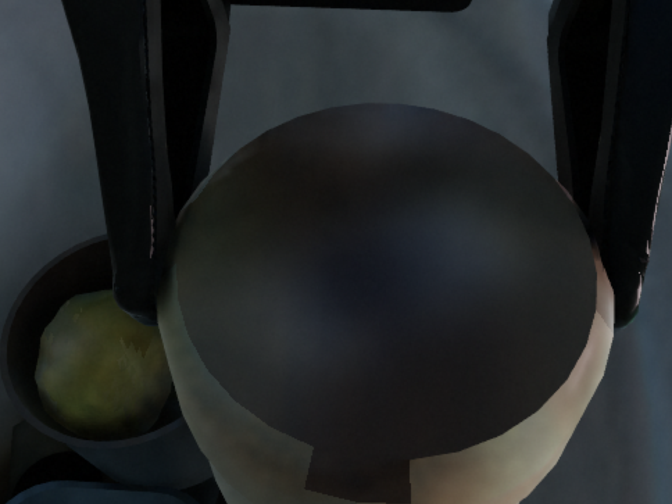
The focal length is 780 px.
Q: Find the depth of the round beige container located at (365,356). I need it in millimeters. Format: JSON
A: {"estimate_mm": 92}
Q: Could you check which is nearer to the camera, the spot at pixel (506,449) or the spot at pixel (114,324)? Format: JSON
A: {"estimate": "spot at pixel (506,449)"}
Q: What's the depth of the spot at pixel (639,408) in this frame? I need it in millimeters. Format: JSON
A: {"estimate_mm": 217}
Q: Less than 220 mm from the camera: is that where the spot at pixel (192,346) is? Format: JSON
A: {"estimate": true}
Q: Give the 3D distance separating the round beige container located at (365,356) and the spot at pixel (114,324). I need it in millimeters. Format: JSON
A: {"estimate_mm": 207}
